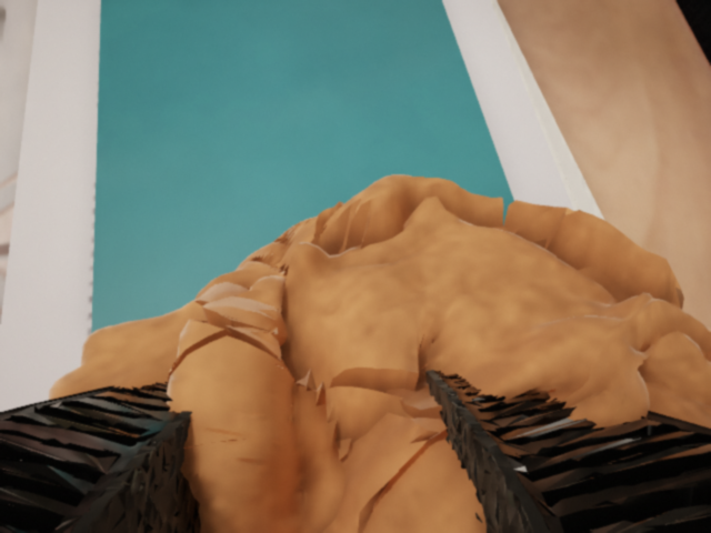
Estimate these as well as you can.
In terms of depth, which comes first from the camera: the spot at pixel (x=366, y=330) or the spot at pixel (x=330, y=143)? Answer in a sentence.
It's the spot at pixel (x=366, y=330).
The spot at pixel (x=627, y=279): how much farther than the spot at pixel (x=227, y=363)? Tell me briefly.
Looks like 1.3 inches.
quick check: the spot at pixel (x=40, y=368) or the spot at pixel (x=706, y=399) closer to cam? Answer in a sentence.
The spot at pixel (x=706, y=399) is closest.
Not the pixel distance, the real one: how far is the spot at pixel (x=486, y=166) from the spot at pixel (x=330, y=143)? Tell me briefly.
Approximately 2.4 inches.
